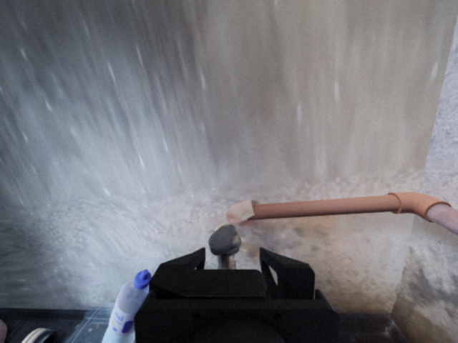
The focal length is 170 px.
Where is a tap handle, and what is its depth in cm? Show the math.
Location: (228, 236)
Edges: (209, 247), (238, 233)
Size in the image = √((238 − 209)² + (247 − 233)²) = 32 px
Actual size ≈ 3.6 cm
Depth = focal length × actual size / size in the image = 170 × 3.6 / 32 = 19.1 cm
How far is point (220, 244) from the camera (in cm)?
18.7
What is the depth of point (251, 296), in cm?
9.0
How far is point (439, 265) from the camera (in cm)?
24.7
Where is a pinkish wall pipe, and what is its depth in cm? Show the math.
Location: (447, 213)
Edges: (441, 226), (451, 207)
Size in the image = √((451 − 441)² + (226 − 207)²) = 21 px
Actual size ≈ 2.7 cm
Depth = focal length × actual size / size in the image = 170 × 2.7 / 21 = 21.9 cm
